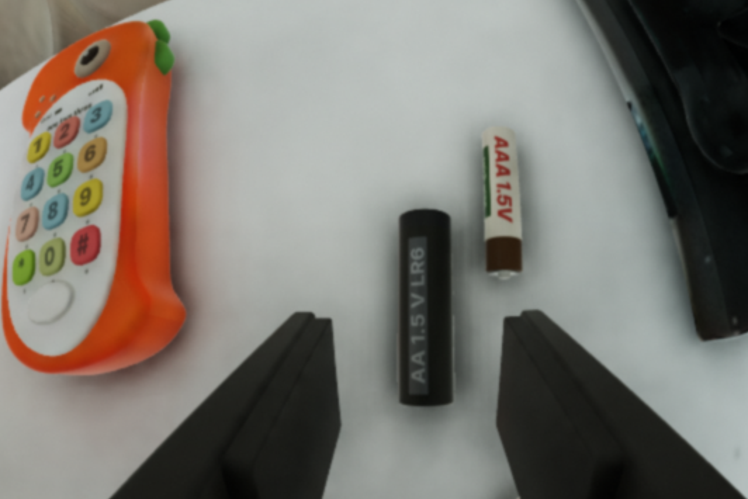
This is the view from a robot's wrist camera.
Query: The small white battery at pixel (x=502, y=221), the black battery at pixel (x=430, y=380): which is nearer to the fingertips?
Result: the black battery
Query: In image space from the wrist cam, does the gripper go up or down toward the point at (x=120, y=110)?
Result: up
Query: The orange dinosaur toy phone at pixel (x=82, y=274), relative to the gripper: left side or right side?
Result: left
